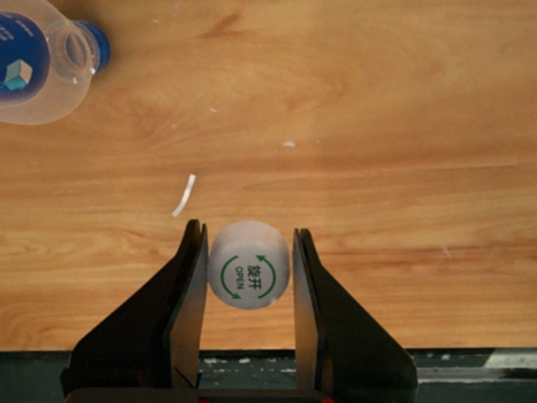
(1) side-to-side offset of the blue bottle cap at pixel column 101, row 37 from fingertips
Roughly is fine.
Solution: It comes to 8 cm to the left.
(2) side-to-side offset of the thin white scrap from fingertips
Roughly is fine.
Solution: It comes to 4 cm to the left.
(3) What's the forward offset of the blue bottle cap at pixel column 101, row 37 from the fingertips along the tool axis? Roughly is fine.
Solution: I'd say 12 cm.
(4) Forward distance along the approach axis, fingertips to the thin white scrap? Roughly is fine.
Solution: 12 cm ahead.
